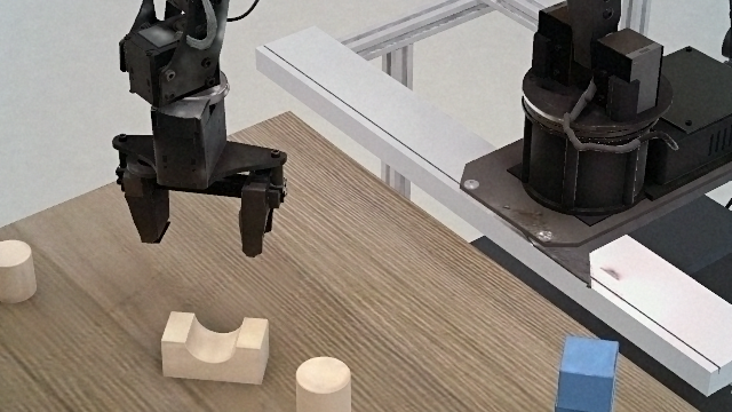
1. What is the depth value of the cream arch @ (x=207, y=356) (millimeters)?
1025mm
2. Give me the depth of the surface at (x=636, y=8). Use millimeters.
1622mm
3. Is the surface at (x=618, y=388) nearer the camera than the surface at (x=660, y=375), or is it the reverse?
the surface at (x=618, y=388)
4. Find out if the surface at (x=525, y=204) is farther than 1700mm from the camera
no
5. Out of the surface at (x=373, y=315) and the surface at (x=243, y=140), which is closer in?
the surface at (x=373, y=315)
